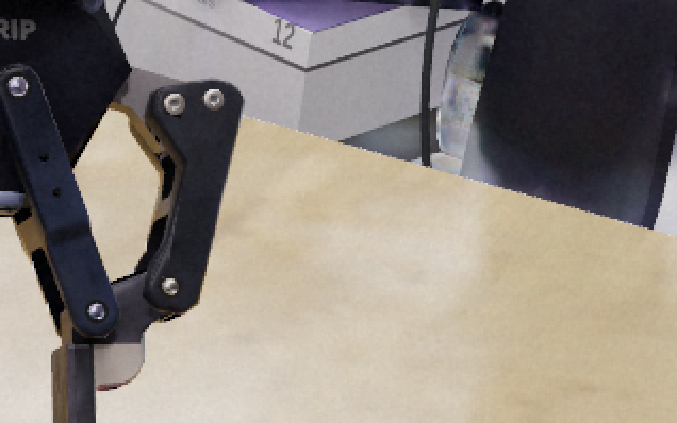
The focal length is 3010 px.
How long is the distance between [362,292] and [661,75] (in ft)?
0.731

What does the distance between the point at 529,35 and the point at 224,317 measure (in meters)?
0.271

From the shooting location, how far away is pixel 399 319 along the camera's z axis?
1.104 metres

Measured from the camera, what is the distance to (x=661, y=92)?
1.284 m

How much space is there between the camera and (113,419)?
1.006m

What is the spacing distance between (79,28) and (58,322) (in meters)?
0.073

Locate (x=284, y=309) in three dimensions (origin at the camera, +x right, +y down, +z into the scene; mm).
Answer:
(-20, 36, 1100)

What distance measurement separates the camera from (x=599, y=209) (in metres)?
1.314

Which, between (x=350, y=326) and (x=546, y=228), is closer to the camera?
(x=350, y=326)

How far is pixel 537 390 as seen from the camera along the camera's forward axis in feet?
3.502

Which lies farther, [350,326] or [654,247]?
[654,247]

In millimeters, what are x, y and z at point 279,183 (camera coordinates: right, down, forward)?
(-23, -11, 1203)

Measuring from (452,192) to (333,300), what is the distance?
0.124 metres

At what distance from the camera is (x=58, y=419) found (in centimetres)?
73.0

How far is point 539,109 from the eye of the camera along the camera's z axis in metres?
1.309

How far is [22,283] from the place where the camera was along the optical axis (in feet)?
3.577

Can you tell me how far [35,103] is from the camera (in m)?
0.720

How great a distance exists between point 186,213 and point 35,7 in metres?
0.062

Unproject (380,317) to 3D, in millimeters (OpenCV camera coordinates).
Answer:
(15, 39, 1104)

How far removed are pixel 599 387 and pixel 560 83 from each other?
255 mm
